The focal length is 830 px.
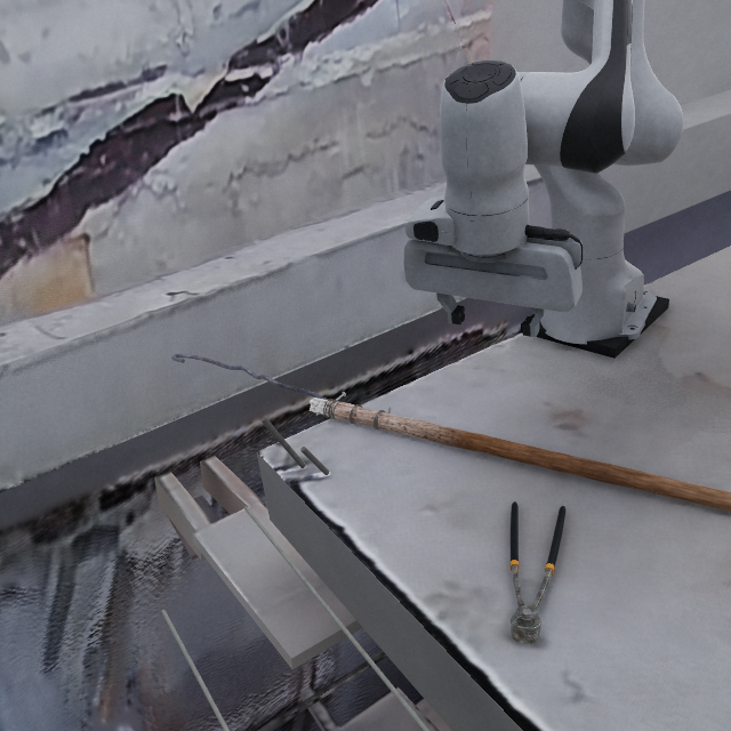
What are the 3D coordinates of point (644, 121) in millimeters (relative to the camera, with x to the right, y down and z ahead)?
(381, -333, 1139)

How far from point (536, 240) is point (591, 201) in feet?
1.34

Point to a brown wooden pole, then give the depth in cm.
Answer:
(409,428), 117.3 cm

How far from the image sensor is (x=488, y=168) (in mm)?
818

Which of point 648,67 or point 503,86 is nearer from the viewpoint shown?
point 503,86

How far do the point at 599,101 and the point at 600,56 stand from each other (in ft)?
0.21

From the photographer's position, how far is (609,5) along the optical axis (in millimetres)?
864

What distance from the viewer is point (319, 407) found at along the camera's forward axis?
1.24m

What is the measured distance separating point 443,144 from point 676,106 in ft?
1.61

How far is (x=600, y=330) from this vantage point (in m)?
1.33

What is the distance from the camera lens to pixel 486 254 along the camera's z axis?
87.4 centimetres

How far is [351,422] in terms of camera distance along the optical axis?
1.22 m

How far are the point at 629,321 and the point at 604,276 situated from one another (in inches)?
4.57

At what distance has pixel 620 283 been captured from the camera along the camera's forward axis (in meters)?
1.31

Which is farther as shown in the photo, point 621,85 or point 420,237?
point 420,237

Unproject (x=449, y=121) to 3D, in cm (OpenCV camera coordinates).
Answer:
(8.2, -23.7, 81.1)

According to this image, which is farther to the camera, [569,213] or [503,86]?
[569,213]

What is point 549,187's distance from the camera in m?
1.26
